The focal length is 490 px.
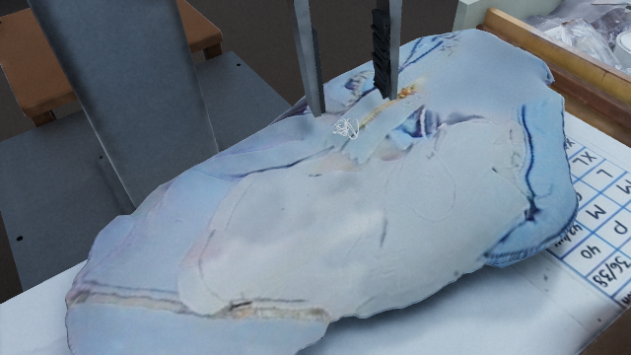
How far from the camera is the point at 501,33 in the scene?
64.2 cm

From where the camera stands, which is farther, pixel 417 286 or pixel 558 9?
pixel 558 9

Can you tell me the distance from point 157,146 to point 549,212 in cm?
55.9

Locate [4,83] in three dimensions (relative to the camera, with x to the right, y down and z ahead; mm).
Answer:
(-1126, -341, 1759)

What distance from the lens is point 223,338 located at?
8.96 inches

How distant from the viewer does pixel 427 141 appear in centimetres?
30.0

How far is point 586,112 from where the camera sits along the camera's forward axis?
0.59 m

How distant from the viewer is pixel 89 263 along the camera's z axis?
267 millimetres

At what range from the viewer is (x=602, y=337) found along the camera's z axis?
0.768ft

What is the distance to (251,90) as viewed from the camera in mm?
959

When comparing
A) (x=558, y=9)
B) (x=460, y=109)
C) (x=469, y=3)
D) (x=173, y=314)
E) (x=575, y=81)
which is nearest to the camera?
(x=173, y=314)

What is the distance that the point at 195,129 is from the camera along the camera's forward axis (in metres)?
0.71

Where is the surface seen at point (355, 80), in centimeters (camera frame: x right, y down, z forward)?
(2.8, -6.8, 33.8)

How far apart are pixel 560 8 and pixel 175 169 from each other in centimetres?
63.9

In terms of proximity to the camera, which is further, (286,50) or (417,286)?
(286,50)

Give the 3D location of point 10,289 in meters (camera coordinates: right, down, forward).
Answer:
(-0.726, 0.266, 1.156)

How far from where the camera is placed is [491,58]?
1.181ft

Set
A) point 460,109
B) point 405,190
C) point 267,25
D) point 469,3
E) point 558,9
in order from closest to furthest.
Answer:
point 405,190 < point 460,109 < point 469,3 < point 558,9 < point 267,25

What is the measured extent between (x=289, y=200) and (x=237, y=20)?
6.055ft

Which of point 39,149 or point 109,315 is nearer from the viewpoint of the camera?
point 109,315

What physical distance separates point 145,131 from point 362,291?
50.7 centimetres

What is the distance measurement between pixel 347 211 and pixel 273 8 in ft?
6.27

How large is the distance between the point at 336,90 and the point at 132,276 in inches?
6.89
